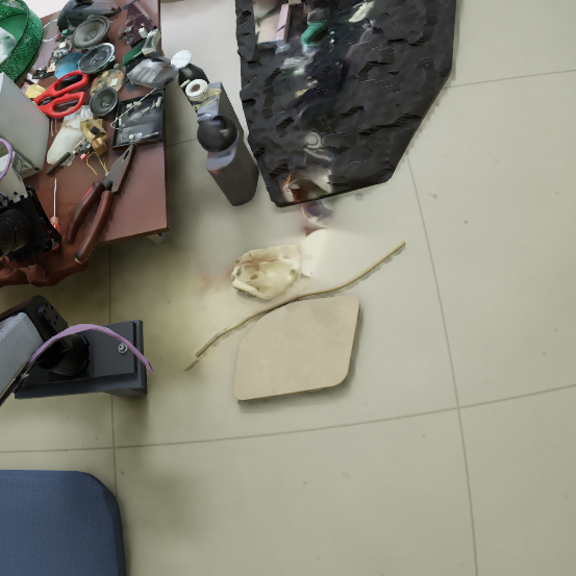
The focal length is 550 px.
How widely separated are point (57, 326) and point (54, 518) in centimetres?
42.1

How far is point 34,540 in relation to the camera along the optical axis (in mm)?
852

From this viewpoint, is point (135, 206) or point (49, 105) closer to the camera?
point (135, 206)

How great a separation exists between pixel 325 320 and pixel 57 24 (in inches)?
32.37

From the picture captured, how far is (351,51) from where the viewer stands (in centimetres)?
102.6

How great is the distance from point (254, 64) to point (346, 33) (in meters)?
0.206

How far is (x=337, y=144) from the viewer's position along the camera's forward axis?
38.38 inches

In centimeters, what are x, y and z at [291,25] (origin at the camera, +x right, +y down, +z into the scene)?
(1.4, -56.6, 110.0)

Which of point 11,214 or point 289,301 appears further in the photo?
point 289,301

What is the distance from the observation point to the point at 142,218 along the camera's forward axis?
825 millimetres

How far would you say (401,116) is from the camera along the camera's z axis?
3.227 ft

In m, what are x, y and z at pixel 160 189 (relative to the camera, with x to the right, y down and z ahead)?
(-0.197, -0.155, 0.834)

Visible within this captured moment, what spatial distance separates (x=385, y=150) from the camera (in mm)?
974

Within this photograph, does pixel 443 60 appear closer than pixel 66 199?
No

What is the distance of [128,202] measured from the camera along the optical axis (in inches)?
33.05

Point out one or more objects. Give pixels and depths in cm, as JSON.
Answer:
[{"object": "beige slab", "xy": [301, 331], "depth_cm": 90.6}]

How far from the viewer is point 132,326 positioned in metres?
0.751

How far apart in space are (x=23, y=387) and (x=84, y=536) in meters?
0.292
